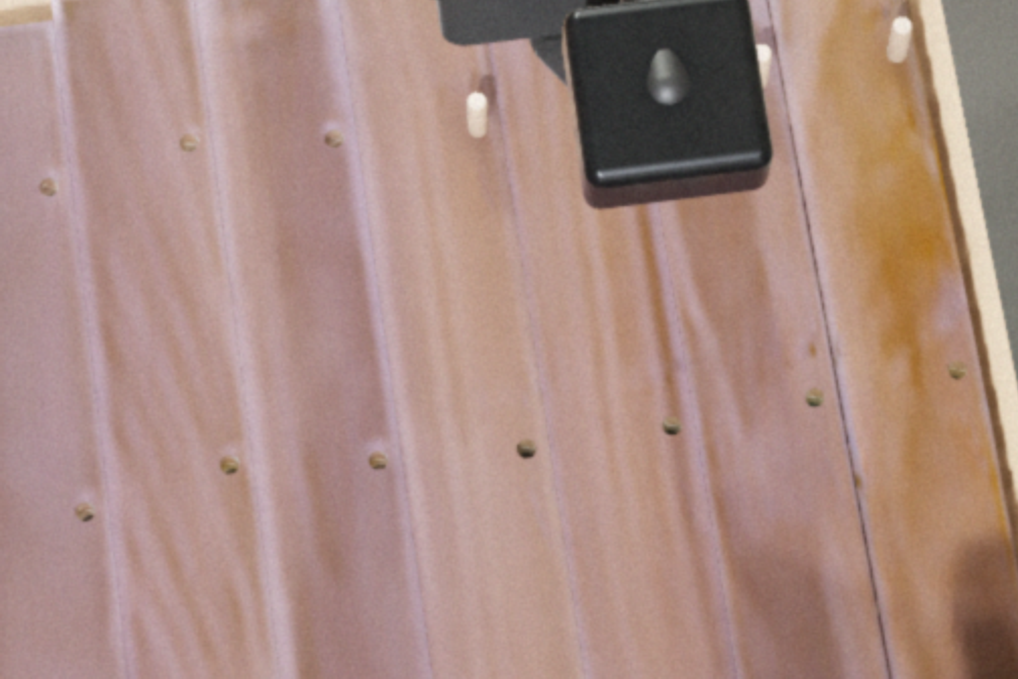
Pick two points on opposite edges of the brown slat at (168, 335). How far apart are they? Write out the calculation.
Physical size ≈ 4.0 cm
Opposite edges: (91, 345), (236, 327)
Size in the image = √((236 - 91)² + (345 - 327)²) = 146 px
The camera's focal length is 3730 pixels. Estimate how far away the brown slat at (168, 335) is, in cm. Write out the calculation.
Depth = focal length × physical size / size in the image = 3730 × 4.0 / 146 = 102.2 cm
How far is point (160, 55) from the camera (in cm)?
104.9
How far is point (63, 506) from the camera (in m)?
1.00
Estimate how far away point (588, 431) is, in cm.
101.4
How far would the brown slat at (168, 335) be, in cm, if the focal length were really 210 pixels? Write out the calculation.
Depth = focal length × physical size / size in the image = 210 × 4.0 / 146 = 5.8 cm
